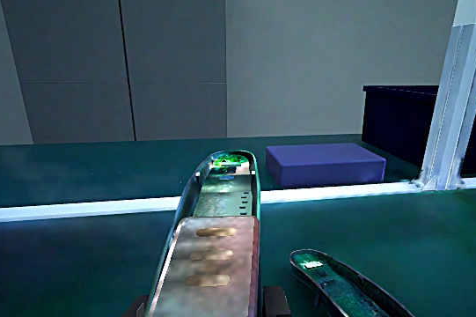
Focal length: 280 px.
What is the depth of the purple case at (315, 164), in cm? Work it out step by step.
Real size ~ 21.7 cm
Endpoints: (265, 167), (386, 162)
Size in the image = sqrt((386 - 265)**2 + (167 - 162)**2) = 121 px
Depth = focal length * real size / size in the image = 280 * 21.7 / 121 = 50.2 cm
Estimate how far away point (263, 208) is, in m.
0.423
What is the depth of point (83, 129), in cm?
99.9
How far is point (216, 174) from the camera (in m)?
0.210
